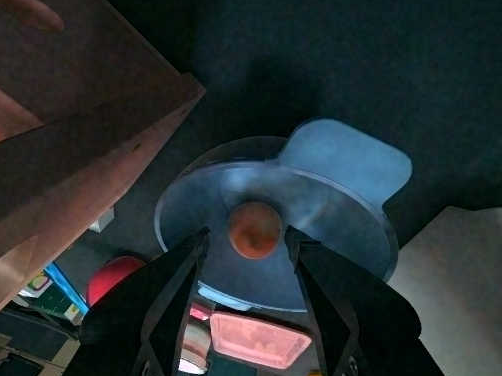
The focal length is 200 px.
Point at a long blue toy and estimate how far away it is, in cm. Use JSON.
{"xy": [67, 290], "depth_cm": 20.6}
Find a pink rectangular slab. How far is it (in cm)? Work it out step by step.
Location: (236, 329)
Edges: (211, 329), (301, 352)
Span in pixels = √((301 − 211)² + (352 − 329)²) = 93 px
Actual span ≈ 14.7 cm
Depth = focal length × actual span / span in pixels = 200 × 14.7 / 93 = 31.6 cm
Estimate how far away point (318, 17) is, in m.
0.085
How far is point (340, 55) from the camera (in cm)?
9.1
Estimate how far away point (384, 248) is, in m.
0.090
